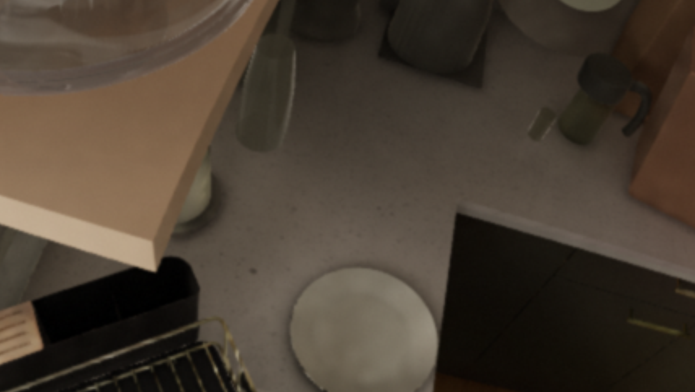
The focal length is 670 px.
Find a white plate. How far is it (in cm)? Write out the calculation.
Pixel: (354, 316)
Edges: (290, 336), (436, 336)
Size in pixels = 436 - 290 = 146 px
Physical size ~ 21.9 cm
Depth = focal length * physical size / size in pixels = 670 * 21.9 / 146 = 100.5 cm
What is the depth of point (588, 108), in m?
1.27
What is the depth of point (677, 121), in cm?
112.2
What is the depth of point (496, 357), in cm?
175.5
